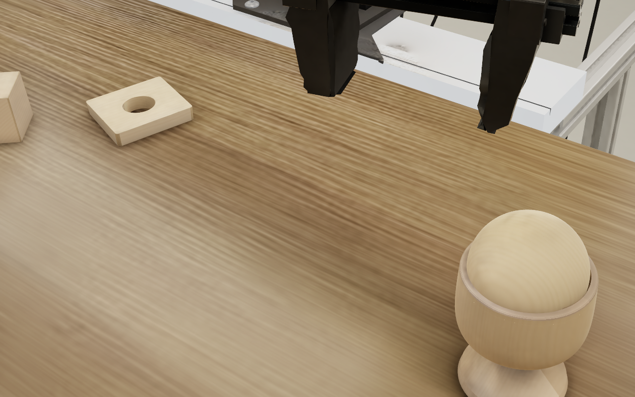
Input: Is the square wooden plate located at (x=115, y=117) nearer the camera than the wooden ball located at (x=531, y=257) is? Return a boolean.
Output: False
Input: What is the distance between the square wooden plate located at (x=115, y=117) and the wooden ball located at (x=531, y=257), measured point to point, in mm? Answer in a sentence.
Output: The estimated distance from the wooden ball located at (x=531, y=257) to the square wooden plate located at (x=115, y=117) is 278 mm.
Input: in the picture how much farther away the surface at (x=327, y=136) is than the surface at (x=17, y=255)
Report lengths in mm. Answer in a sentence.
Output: The surface at (x=327, y=136) is more remote from the camera than the surface at (x=17, y=255) by 68 mm.
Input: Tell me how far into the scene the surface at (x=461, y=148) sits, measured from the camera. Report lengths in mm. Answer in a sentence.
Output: The depth of the surface at (x=461, y=148) is 462 mm.
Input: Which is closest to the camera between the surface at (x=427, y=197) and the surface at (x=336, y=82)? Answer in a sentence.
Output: The surface at (x=427, y=197) and the surface at (x=336, y=82) differ in depth, and the closer of them is the surface at (x=336, y=82).
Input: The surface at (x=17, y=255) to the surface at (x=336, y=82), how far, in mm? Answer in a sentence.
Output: The surface at (x=17, y=255) and the surface at (x=336, y=82) sit about 195 mm from each other.
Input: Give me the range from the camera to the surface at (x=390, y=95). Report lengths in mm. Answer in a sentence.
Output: In this image, the depth of the surface at (x=390, y=95) is roughly 507 mm.
